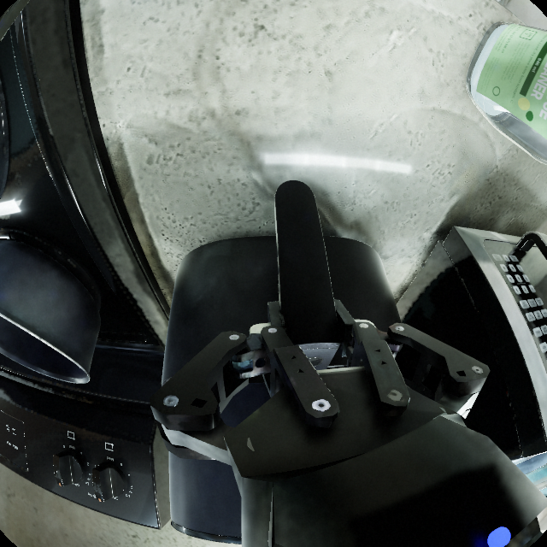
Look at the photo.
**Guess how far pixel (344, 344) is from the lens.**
136mm

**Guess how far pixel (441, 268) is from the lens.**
268mm

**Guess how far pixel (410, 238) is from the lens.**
290mm

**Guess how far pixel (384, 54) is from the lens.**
134mm

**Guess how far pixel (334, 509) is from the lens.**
28mm

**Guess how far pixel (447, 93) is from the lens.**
151mm

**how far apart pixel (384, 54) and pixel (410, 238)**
218mm

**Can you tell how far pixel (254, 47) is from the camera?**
134mm

